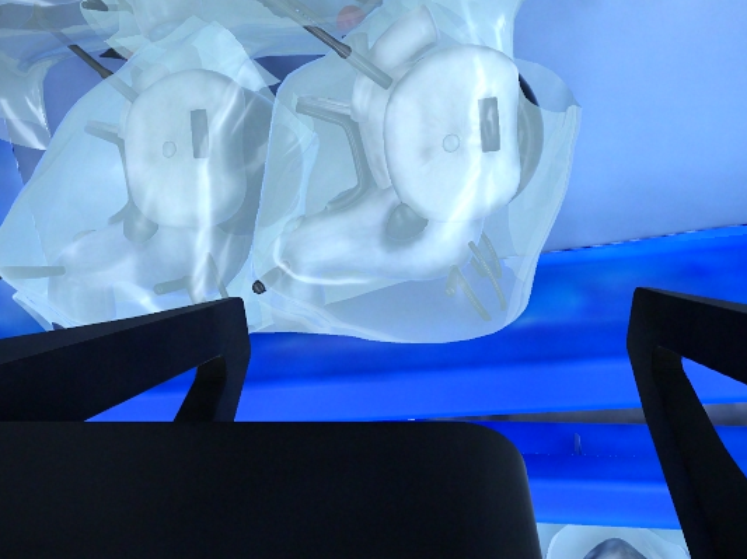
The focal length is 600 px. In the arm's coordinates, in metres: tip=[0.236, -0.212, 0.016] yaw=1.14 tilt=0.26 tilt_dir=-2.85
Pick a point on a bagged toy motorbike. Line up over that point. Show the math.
Bagged toy motorbike: pixel (425, 188)
Where the gripper would land: (471, 259)
Offset right in the image ≈ -0.014 m
Offset up in the image ≈ 0.022 m
Image right, in the arm's axes = (cos(yaw), sin(yaw)) = (cos(1.14), sin(1.14)) = (0.418, 0.909)
Image up, in the arm's axes = (-sin(yaw), cos(yaw)) = (-0.909, 0.418)
Move = offset right · image right + offset up · image up = -0.014 · (0.418, 0.909) + 0.022 · (-0.909, 0.418) = (-0.026, -0.004) m
Target = tip + move = (0.236, -0.212) + (-0.026, -0.004) = (0.210, -0.216) m
Distance to move = √((-0.026)² + (-0.004)²) = 0.026 m
Already lined up (within 0.02 m)? 0.026 ≥ 0.02, so no
